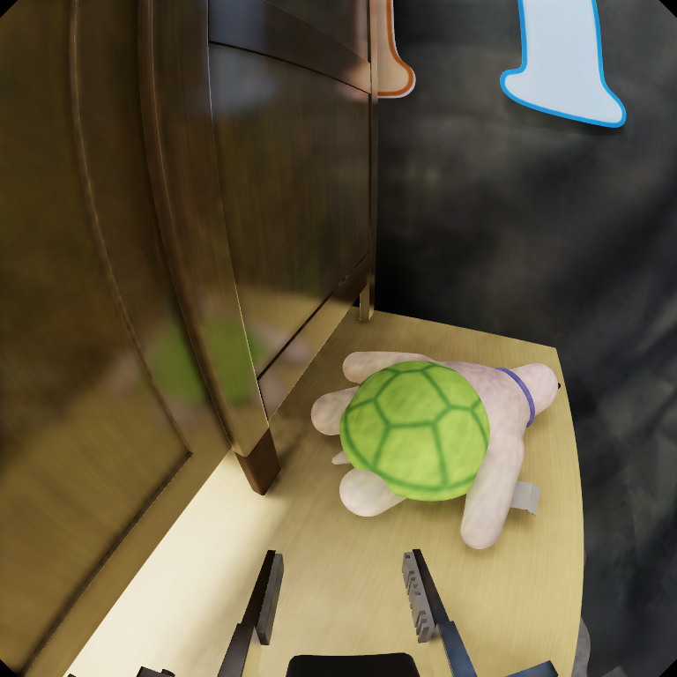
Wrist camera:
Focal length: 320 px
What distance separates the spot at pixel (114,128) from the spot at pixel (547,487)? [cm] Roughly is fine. 44
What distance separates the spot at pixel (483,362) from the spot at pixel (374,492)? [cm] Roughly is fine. 29
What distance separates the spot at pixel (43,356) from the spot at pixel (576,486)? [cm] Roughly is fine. 44
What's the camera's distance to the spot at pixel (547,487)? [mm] 264
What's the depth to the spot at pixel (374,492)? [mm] 220
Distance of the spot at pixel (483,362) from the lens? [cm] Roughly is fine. 44
